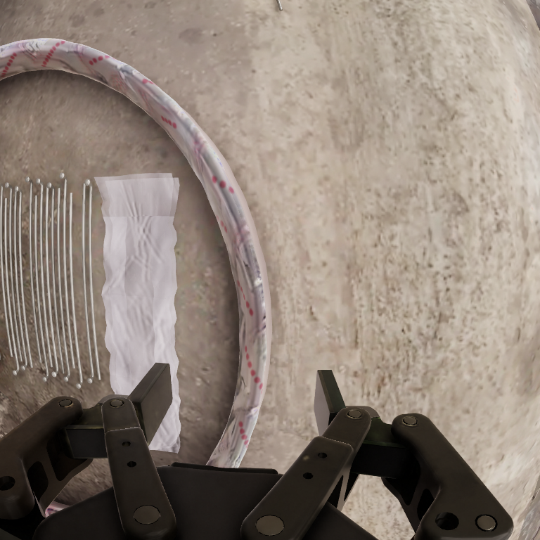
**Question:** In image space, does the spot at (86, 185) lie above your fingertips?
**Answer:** Yes.

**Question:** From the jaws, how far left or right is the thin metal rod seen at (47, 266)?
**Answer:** 0.169 meters to the left.

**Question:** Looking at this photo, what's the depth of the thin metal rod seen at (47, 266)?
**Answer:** 0.245 meters.

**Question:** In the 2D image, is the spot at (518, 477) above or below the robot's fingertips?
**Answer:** Below.

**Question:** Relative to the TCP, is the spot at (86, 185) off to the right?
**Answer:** No.

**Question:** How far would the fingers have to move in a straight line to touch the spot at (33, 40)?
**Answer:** 0.279 meters.

